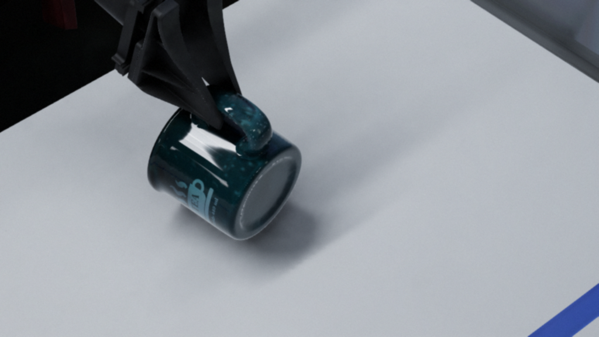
closer to camera: the dark green cup at (188, 161) or the spot at pixel (318, 51)? Answer in JSON.
Answer:
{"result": "dark green cup at (188, 161)"}
Could you estimate how far the spot at pixel (570, 205) is from the camera, in centimeters? Answer in JSON.
Answer:
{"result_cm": 136}
Kindly provide the distance between the spot at pixel (551, 172) and the dark green cup at (188, 161). [centimeters] Answer in JSON.
Answer:
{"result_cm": 34}
What's the depth of the spot at pixel (130, 304) in this frame, in centimeters? Answer in JSON.
Answer:
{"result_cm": 129}
Depth to the spot at pixel (384, 113), please. [centimeters] Answer in JSON.
Answer:
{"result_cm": 145}
Distance from the spot at pixel (564, 326) to the spot at pixel (130, 304), in centimeters? Answer in JSON.
Answer:
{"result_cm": 36}
